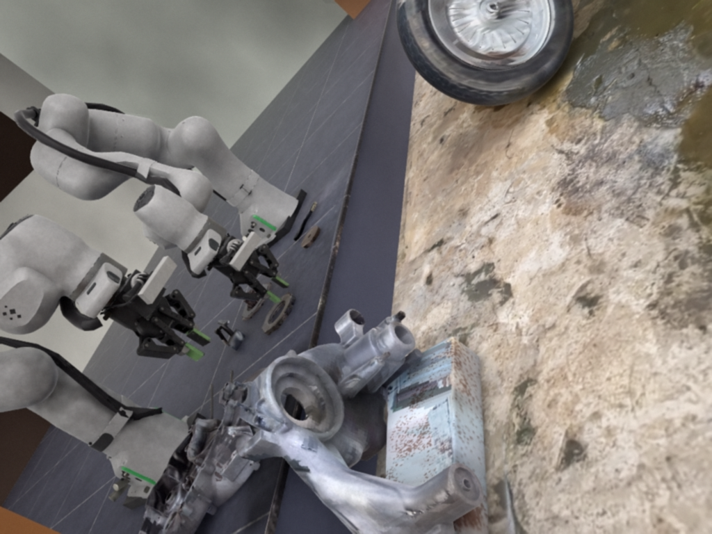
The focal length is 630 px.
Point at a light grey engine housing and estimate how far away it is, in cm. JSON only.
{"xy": [352, 368], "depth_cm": 99.3}
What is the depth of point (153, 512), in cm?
109.8
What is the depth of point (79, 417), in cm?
120.9
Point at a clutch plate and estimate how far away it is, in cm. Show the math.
Location: (268, 327)
Endpoints: (263, 330), (291, 294)
Size in pixels = √((291 − 263)² + (330 − 294)²) = 46 px
True size ≈ 10.0 cm
Depth = focal length × true size ÷ size in pixels = 630 × 10.0 ÷ 46 = 137.0 cm
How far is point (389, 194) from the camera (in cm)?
170.7
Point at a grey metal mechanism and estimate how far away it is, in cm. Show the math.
Location: (236, 341)
Endpoints: (219, 326), (240, 344)
Size in pixels = √((240 − 219)² + (344 − 326)²) = 28 px
True size ≈ 6.4 cm
Depth = focal length × true size ÷ size in pixels = 630 × 6.4 ÷ 28 = 144.0 cm
